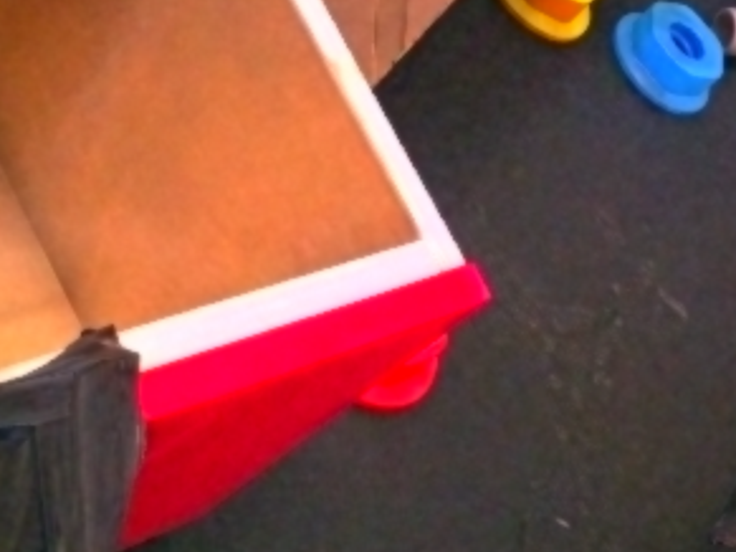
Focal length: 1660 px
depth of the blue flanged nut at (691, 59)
46.6 centimetres
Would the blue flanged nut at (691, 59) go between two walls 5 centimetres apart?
Yes
